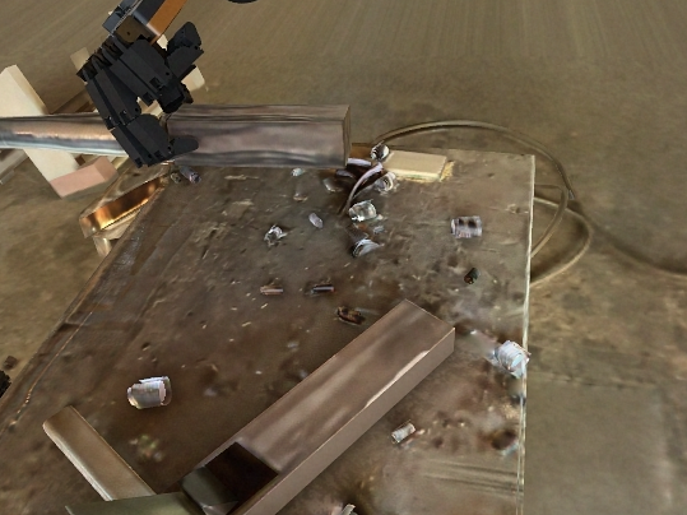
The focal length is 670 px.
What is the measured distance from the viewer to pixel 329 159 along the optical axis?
0.76m

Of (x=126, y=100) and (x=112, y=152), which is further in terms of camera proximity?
(x=112, y=152)

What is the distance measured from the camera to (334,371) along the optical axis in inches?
22.95

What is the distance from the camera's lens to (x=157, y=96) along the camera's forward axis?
2.304ft

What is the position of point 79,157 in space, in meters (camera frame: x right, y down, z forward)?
(-0.808, -0.306, 2.047)

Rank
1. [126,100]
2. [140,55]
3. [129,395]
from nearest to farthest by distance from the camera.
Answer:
[129,395] → [140,55] → [126,100]

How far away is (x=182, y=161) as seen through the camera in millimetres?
790

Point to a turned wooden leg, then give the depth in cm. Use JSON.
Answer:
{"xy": [246, 145], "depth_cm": 76.7}

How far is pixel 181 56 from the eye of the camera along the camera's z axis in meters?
0.70

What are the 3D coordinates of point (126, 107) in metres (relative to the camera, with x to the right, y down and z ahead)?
(-0.230, -0.159, 0.710)

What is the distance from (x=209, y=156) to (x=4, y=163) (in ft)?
5.82

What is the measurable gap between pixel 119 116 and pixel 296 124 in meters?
0.19

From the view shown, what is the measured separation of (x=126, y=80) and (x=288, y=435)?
1.350 ft

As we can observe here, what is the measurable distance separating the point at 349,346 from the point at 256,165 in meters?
0.28

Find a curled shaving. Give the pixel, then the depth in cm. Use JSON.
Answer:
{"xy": [140, 398], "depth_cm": 59.1}

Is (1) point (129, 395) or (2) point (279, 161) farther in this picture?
(2) point (279, 161)

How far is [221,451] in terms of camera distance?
1.722 feet

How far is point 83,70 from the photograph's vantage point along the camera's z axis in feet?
2.40

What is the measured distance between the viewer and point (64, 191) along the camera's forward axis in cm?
208.5
